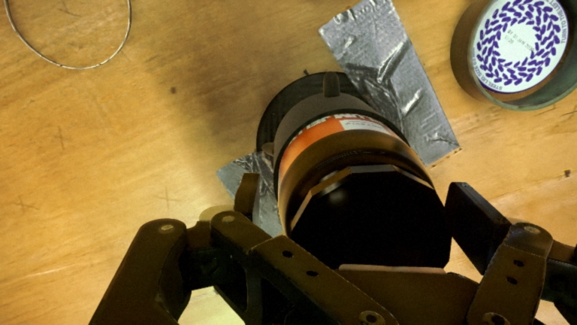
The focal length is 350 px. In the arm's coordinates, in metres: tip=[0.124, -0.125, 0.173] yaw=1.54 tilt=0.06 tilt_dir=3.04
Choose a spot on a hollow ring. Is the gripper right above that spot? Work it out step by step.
Hollow ring: at (566, 76)
Spot straight below the gripper: (328, 140)
Gap right in the picture ≈ 0.150 m
Gap up in the picture ≈ 0.053 m
Picture right, in the arm's axes = (cos(yaw), sin(yaw)) = (cos(1.54), sin(1.54)) = (0.031, 1.000)
Picture up, in the arm's axes = (-sin(yaw), cos(yaw)) = (-1.000, 0.031)
Move = gap right × picture right + gap up × picture up = 0.150 × (0.031, 1.000) + 0.053 × (-1.000, 0.031) = (-0.048, 0.152) m
Target = tip + move = (0.124, -0.125) + (-0.048, 0.152) = (0.076, 0.027) m
Distance to move = √((-0.048)² + 0.152²) = 0.159 m
Lined up (within 0.02 m)? 0.159 ≥ 0.02, so no
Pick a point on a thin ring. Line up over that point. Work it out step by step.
Thin ring: at (129, 19)
Spot straight below the gripper: (328, 140)
Gap right in the picture ≈ -0.134 m
Gap up in the picture ≈ 0.074 m
Picture right, in the arm's axes = (cos(yaw), sin(yaw)) = (cos(1.54), sin(1.54)) = (0.031, 1.000)
Picture up, in the arm's axes = (-sin(yaw), cos(yaw)) = (-1.000, 0.031)
Move = gap right × picture right + gap up × picture up = -0.134 × (0.031, 1.000) + 0.074 × (-1.000, 0.031) = (-0.078, -0.132) m
Target = tip + move = (0.124, -0.125) + (-0.078, -0.132) = (0.046, -0.257) m
Distance to move = √((-0.078)² + (-0.132)²) = 0.153 m
Lined up to begin with (within 0.02 m)? 0.153 ≥ 0.02, so no
